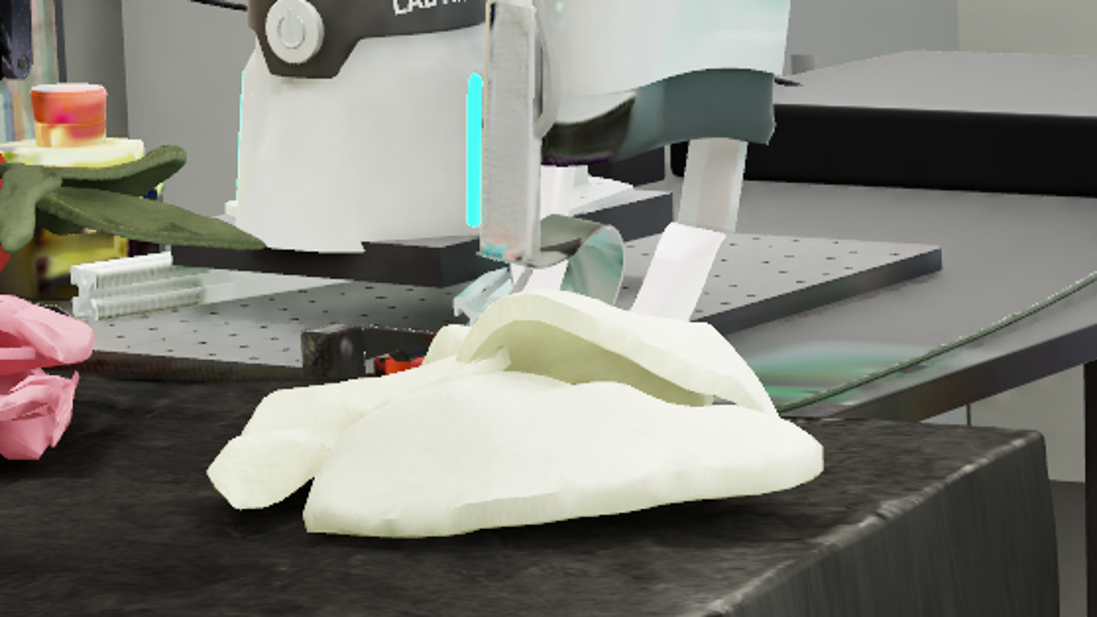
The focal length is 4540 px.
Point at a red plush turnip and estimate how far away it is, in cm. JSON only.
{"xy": [101, 207], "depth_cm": 162.1}
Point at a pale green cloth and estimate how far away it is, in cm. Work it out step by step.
Position in the image: (600, 382)
Edges: (224, 448), (756, 376)
Apparent size = sqrt((756 - 224)**2 + (448 - 376)**2) = 537 px
Actual size ~ 20.9 cm
Depth = focal length * actual size / apparent size = 4540 * 20.9 / 537 = 176.7 cm
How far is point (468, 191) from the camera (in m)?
2.250
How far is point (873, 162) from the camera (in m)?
2.821
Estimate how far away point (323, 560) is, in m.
1.677
